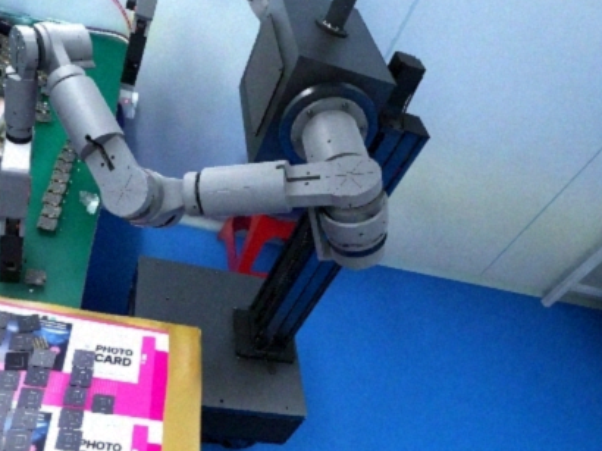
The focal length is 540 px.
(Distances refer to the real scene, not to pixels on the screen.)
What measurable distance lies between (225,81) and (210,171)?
54.66 inches

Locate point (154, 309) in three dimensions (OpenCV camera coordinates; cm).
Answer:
(-43.8, 25.1, 157.8)

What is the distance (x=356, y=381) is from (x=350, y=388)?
2.06 inches

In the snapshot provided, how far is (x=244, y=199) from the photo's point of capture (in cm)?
74.8

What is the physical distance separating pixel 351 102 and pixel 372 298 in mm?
1844

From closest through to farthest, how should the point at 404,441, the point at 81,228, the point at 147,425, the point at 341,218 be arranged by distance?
the point at 341,218 → the point at 147,425 → the point at 81,228 → the point at 404,441

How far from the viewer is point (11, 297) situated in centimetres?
100.5

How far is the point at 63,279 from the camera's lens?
1085mm

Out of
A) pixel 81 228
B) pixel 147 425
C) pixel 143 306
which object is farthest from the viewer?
pixel 143 306

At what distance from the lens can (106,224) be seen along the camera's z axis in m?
2.29

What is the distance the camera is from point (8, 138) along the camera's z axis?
0.86m

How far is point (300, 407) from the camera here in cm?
154.4

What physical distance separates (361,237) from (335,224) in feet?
0.14

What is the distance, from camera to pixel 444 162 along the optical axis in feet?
8.20

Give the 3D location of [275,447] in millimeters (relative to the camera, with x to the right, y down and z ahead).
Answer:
(-90, 778, 1864)

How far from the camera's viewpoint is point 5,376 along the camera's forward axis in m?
0.84

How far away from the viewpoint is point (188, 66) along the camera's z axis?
200.1 centimetres

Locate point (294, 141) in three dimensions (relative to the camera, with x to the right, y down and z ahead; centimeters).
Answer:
(-1.3, -14.1, 92.9)

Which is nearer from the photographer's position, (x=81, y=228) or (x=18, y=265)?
(x=18, y=265)

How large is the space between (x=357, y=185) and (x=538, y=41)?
1755 millimetres

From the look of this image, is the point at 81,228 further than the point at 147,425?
Yes

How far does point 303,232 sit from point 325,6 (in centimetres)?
57.1

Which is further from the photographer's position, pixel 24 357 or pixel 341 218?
pixel 24 357
